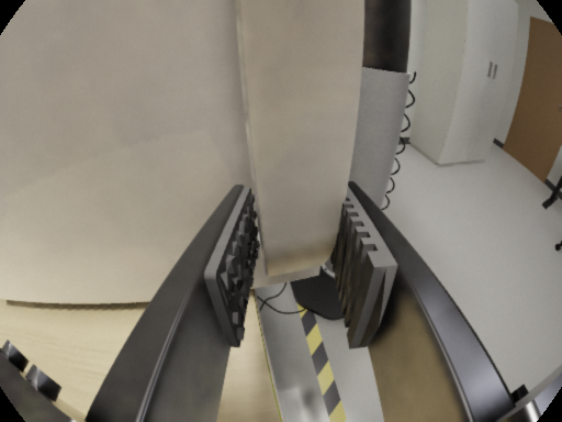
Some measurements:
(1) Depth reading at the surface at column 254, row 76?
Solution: 3.0 cm.
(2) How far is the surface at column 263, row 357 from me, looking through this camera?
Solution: 11.1 cm.
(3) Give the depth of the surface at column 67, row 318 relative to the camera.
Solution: 11.6 cm.
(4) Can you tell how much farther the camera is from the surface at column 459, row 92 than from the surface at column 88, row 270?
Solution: 108.0 cm.
